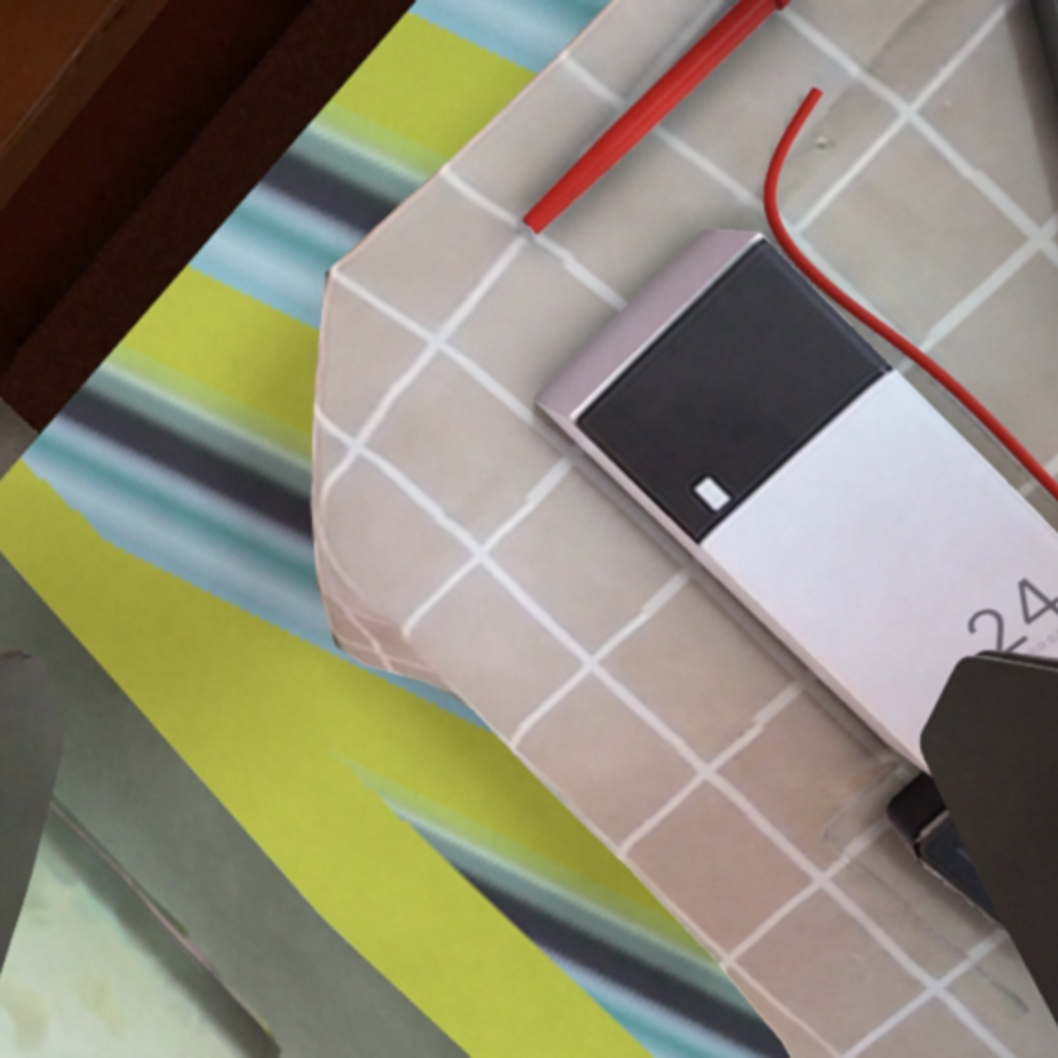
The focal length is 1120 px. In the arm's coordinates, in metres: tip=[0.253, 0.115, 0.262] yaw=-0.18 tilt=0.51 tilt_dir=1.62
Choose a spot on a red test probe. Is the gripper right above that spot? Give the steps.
Red test probe: pixel (686, 68)
Going straight down, the gripper lands at: (504, 405)
Gap right in the image ~ 0.041 m
Gap up in the image ~ 0.082 m
Image right, in the arm's axes = (cos(yaw), sin(yaw)) = (cos(-0.18), sin(-0.18)) = (0.984, -0.179)
Image up, in the arm's axes = (-sin(yaw), cos(yaw)) = (0.179, 0.984)
Move = gap right * image right + gap up * image up = 0.041 * (0.984, -0.179) + 0.082 * (0.179, 0.984) = (0.055, 0.073) m
New position = tip + move = (0.253, 0.115) + (0.055, 0.073) = (0.308, 0.188) m
Distance to move = sqrt(0.055**2 + 0.073**2) = 0.091 m
Lined up (within 0.02 m)? 0.091 >= 0.02, so no
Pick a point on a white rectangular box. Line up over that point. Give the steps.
White rectangular box: pixel (713, 382)
Going straight down, the gripper lands at: (504, 405)
Gap right in the image ~ 0.049 m
Gap up in the image ~ 0.009 m
Image right, in the arm's axes = (cos(yaw), sin(yaw)) = (cos(-0.18), sin(-0.18)) = (0.984, -0.179)
Image up, in the arm's axes = (-sin(yaw), cos(yaw)) = (0.179, 0.984)
Move = gap right * image right + gap up * image up = 0.049 * (0.984, -0.179) + 0.009 * (0.179, 0.984) = (0.050, 0.000) m
New position = tip + move = (0.253, 0.115) + (0.050, 0.000) = (0.303, 0.115) m
Distance to move = sqrt(0.050**2 + 0.000**2) = 0.050 m
Lined up already (within 0.02 m)? 0.050 >= 0.02, so no
